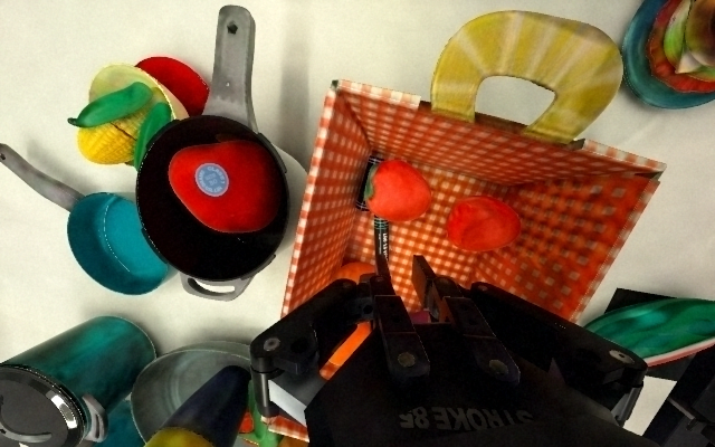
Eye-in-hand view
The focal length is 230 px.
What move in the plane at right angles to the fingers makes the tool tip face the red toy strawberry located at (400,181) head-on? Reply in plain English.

In the plane perpendicular to the gripper's axis, the tool must move to align with the red toy strawberry located at (400,181) by 1 mm to the right and 62 mm up.

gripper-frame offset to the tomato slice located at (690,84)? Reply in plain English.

Using the gripper's own axes, the move from the fingertips to the tomato slice located at (690,84) is 216 mm to the right, 132 mm up and 38 mm forward.

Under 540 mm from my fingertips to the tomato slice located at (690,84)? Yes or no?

Yes.

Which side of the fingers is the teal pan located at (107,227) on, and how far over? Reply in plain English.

Measured sideways from the fingers, the position of the teal pan is 323 mm to the left.

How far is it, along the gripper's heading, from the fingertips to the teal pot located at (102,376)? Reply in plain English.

To be level with the teal pot located at (102,376), the gripper must still advance 33 mm.

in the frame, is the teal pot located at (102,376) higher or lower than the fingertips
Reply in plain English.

In the frame, the teal pot located at (102,376) appears lower than the fingertips.

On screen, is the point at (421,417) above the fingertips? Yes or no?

No.

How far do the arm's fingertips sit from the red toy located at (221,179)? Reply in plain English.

Distance from the claw tips to the red toy located at (221,179) is estimated at 143 mm.

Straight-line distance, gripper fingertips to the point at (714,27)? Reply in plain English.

The point at (714,27) sits 249 mm from the gripper's fingertips.

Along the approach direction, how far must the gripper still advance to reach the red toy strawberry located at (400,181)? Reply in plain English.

The red toy strawberry located at (400,181) lies ahead of the gripper tips, along the gripper axis, by 13 mm.

